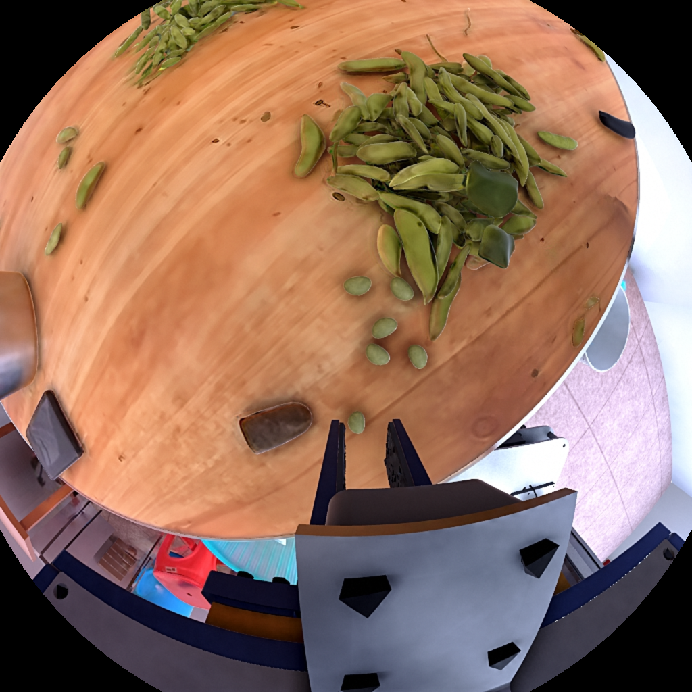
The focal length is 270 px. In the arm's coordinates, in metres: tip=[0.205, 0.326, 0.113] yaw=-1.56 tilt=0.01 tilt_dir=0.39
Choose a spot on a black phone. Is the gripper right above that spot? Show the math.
Black phone: pixel (67, 447)
Spot straight below the gripper: (363, 425)
Offset right in the picture ≈ -0.292 m
Offset up in the picture ≈ -0.060 m
Picture right, in the arm's axes = (cos(yaw), sin(yaw)) = (cos(-1.56), sin(-1.56)) = (0.011, -1.000)
Picture up, in the arm's axes = (-sin(yaw), cos(yaw)) = (1.000, 0.011)
Move = offset right × picture right + offset up × picture up = -0.292 × (0.011, -1.000) + (-0.060) × (1.000, 0.011) = (-0.063, 0.291) m
New position = tip + move = (0.205, 0.326) + (-0.063, 0.291) = (0.142, 0.617) m
Length of the move = √((-0.063)² + 0.291²) = 0.298 m
Lined up (within 0.02 m)? 0.298 ≥ 0.02, so no
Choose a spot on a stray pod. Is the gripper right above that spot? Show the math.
Stray pod: pixel (94, 173)
Spot straight below the gripper: (363, 425)
Offset right in the picture ≈ -0.204 m
Offset up in the picture ≈ 0.180 m
Picture right, in the arm's axes = (cos(yaw), sin(yaw)) = (cos(-1.56), sin(-1.56)) = (0.011, -1.000)
Picture up, in the arm's axes = (-sin(yaw), cos(yaw)) = (1.000, 0.011)
Move = offset right × picture right + offset up × picture up = -0.204 × (0.011, -1.000) + 0.180 × (1.000, 0.011) = (0.178, 0.206) m
New position = tip + move = (0.205, 0.326) + (0.178, 0.206) = (0.383, 0.532) m
Length of the move = √(0.178² + 0.206²) = 0.272 m
Lined up (within 0.02 m)? 0.272 ≥ 0.02, so no
